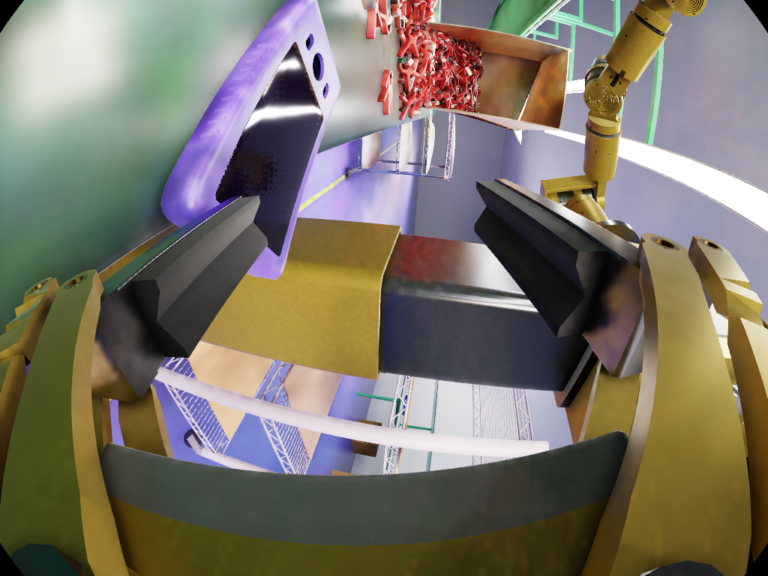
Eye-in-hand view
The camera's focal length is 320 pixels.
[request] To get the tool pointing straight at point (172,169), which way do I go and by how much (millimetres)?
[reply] Left by 93 mm, then up by 21 mm
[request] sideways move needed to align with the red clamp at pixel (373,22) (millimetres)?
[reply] Right by 3 mm
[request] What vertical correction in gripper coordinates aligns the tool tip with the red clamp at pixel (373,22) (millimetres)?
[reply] Up by 197 mm
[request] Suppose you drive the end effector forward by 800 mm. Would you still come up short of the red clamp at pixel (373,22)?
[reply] Nope
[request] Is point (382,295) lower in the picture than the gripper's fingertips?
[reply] Yep
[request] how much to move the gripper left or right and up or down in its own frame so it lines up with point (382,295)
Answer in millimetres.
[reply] Right by 9 mm, then down by 137 mm
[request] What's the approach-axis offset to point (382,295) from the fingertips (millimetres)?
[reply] 156 mm
